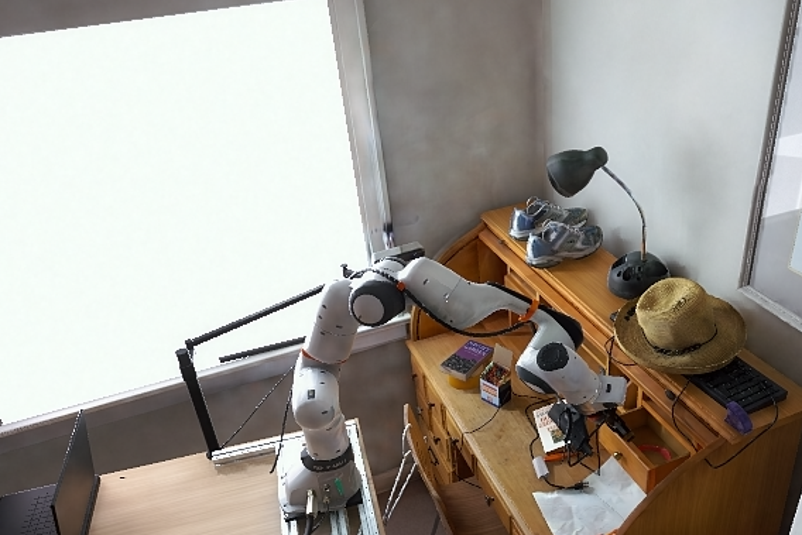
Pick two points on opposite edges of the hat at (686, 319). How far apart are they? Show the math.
Physical size ≈ 21.4 cm
Opposite edges: (655, 370), (705, 290)
Apparent size = √((705 − 655)² + (370 − 290)²) = 94 px
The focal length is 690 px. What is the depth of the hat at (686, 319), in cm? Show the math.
Distance from the camera = focal length × physical size ÷ apparent size = 690 × 21.4 ÷ 94 = 157.1 cm
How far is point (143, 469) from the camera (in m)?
2.02
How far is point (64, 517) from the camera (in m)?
1.65
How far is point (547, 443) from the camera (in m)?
1.97
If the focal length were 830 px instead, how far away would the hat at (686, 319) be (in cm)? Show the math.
Distance from the camera = focal length × physical size ÷ apparent size = 830 × 21.4 ÷ 94 = 189.0 cm
